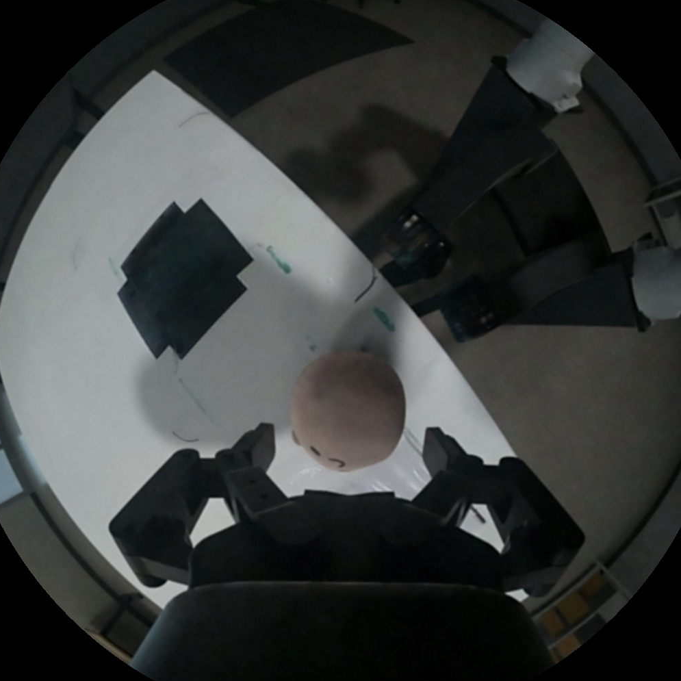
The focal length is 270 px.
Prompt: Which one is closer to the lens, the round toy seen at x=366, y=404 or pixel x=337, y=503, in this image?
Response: Pixel x=337, y=503 is closer to the camera.

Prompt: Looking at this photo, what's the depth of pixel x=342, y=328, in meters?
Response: Around 0.236 m.

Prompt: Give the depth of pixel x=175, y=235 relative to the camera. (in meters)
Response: Approximately 0.234 m.

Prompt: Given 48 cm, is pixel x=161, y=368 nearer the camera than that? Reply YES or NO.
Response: YES

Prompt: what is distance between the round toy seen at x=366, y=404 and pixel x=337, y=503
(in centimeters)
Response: approx 9.0 cm

